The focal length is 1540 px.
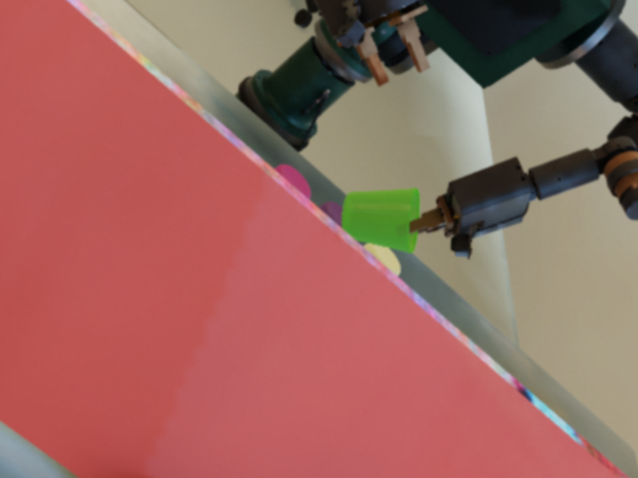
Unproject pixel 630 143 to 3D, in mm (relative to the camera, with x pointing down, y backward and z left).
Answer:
(-118, -1889, -382)

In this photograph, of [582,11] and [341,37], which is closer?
[341,37]

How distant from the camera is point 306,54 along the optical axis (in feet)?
7.759

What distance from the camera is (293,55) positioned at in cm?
239.1

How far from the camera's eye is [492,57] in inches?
88.77

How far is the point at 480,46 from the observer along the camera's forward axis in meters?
2.241

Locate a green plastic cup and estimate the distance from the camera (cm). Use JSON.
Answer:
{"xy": [371, 214], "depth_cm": 183.4}

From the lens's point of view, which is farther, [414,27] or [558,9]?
[558,9]

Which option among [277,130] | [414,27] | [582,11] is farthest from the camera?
[277,130]

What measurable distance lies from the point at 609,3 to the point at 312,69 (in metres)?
0.467

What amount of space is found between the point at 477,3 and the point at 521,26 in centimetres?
7.3

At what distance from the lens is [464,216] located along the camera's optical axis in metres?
1.837

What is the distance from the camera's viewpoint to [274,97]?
2390 mm

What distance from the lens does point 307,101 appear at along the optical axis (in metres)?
2.379

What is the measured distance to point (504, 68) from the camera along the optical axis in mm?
2264

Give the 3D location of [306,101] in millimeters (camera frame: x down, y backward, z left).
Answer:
(-213, -2379, 19)

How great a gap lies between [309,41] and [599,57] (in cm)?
44.5

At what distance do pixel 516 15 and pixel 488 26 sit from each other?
47 mm
